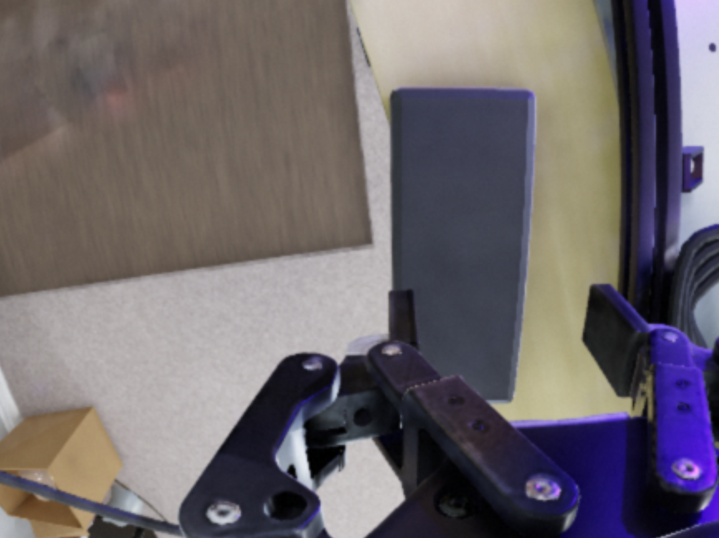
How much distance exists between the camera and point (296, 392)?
10.7 centimetres

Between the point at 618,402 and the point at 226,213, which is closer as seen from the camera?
the point at 618,402

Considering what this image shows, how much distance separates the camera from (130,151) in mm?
1033

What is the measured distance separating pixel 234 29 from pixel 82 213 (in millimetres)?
549

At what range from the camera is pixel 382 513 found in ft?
4.370

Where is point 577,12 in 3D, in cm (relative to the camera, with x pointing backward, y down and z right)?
(-22.0, -12.8, 10.7)

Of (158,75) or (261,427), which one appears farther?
(158,75)

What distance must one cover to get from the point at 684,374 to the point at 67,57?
123.5cm

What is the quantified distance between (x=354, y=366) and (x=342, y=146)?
921 mm

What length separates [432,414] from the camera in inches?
3.55

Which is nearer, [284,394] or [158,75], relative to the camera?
[284,394]

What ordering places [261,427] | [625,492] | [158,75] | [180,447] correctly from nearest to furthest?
[625,492], [261,427], [158,75], [180,447]

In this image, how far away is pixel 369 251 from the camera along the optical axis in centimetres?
107.1

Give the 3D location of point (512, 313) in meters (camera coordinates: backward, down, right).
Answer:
(-0.239, 0.021, 0.073)

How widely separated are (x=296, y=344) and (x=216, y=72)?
0.614 m

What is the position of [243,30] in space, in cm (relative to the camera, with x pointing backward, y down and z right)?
(-93.6, -47.0, -23.6)

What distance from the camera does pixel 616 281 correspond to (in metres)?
0.265

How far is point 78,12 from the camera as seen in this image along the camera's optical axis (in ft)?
3.046

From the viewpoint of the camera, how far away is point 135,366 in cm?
121.0

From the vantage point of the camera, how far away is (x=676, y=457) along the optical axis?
71mm

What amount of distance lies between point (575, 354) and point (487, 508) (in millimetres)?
232

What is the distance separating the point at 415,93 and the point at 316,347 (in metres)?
0.987

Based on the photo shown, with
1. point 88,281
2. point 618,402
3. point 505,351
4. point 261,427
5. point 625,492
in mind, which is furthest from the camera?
point 88,281
